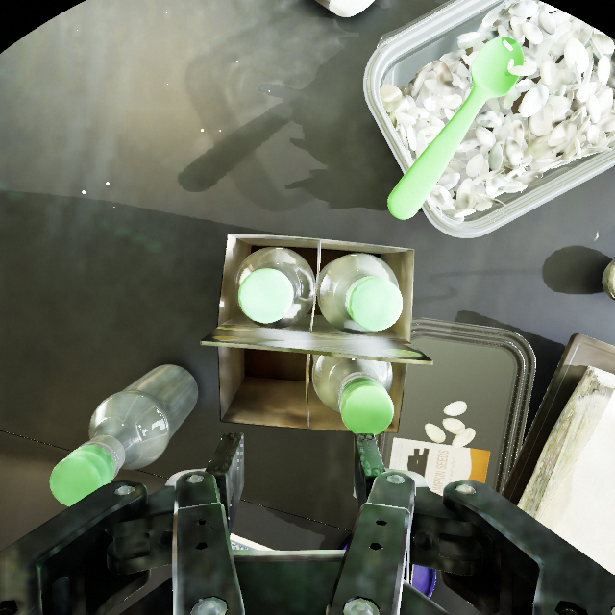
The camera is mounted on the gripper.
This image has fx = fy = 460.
left/right distance from the fingertips to the green utensil at (489, 60)
Tell me briefly. Best guess: 13.2 centimetres right.
side-to-side offset of the bottle at (134, 422) from fingertips
Tell me briefly. Around 10.1 centimetres left.
How far from the tips of my gripper is the clear food container at (407, 34)? Tell me briefly. About 27.0 centimetres straight-line.
